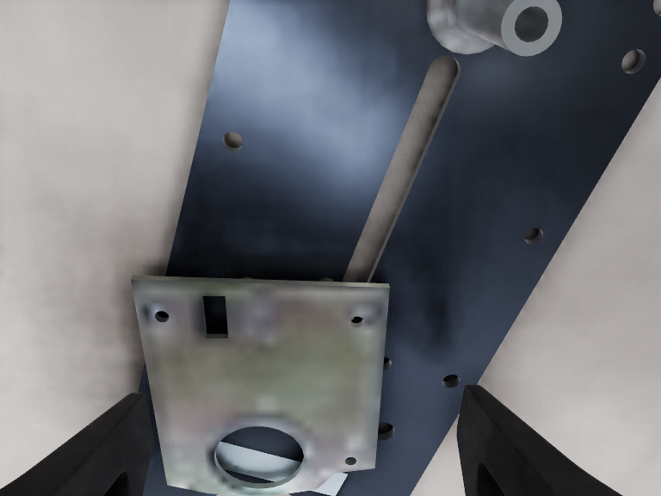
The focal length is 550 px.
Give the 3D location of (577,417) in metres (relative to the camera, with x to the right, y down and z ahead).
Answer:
(0.062, 0.043, 0.139)

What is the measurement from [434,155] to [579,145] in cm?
2.7

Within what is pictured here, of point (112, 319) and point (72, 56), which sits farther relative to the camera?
point (112, 319)

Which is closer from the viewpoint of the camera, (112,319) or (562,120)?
(562,120)

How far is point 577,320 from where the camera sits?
0.124 meters

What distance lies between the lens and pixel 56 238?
0.364 feet

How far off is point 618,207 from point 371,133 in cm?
5.4

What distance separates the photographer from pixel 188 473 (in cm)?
13.0

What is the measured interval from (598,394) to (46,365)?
5.16 inches

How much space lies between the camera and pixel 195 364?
0.115 metres

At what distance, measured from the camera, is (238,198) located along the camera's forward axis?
0.103 m

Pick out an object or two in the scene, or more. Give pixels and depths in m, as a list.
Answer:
- metal plate [305,350]: 0.114 m

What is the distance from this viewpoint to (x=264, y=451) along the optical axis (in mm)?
135

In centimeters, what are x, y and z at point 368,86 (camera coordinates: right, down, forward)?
(0.7, -2.8, 9.4)

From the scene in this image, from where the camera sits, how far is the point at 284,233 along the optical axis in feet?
0.351

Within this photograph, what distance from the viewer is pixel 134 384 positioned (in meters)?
0.129
